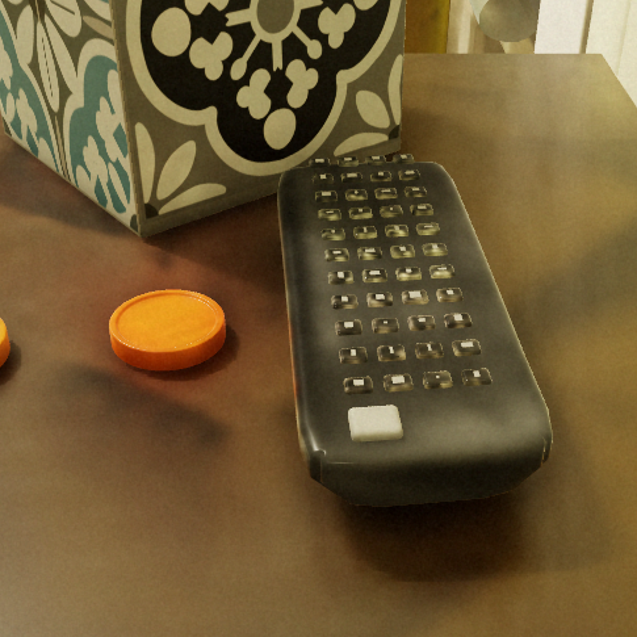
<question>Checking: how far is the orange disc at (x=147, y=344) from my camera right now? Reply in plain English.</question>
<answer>The camera sees the orange disc at (x=147, y=344) at a depth of 11.0 inches.</answer>
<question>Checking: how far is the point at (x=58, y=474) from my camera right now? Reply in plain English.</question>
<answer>From the viewpoint of this photo, the point at (x=58, y=474) is 9.7 inches away.</answer>
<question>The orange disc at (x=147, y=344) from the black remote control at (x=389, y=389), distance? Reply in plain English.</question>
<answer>A straight line from the orange disc at (x=147, y=344) to the black remote control at (x=389, y=389) would be 3.1 inches long.</answer>
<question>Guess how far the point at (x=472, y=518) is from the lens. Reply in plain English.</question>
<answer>The estimated depth of the point at (x=472, y=518) from the camera is 9.1 inches.</answer>
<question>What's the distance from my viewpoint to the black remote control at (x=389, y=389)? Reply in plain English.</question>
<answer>The black remote control at (x=389, y=389) appears at a camera distance of 9.1 inches.</answer>
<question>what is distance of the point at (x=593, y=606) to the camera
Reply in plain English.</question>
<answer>The distance from the camera to the point at (x=593, y=606) is 8.2 inches.</answer>
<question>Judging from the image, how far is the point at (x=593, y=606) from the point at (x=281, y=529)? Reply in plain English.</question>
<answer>The segment joining the point at (x=593, y=606) and the point at (x=281, y=529) has a length of 2.7 inches.</answer>
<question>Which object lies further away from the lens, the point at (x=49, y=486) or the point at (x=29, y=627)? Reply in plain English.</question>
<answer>As for the point at (x=49, y=486) and the point at (x=29, y=627), the farther away is the point at (x=49, y=486).</answer>
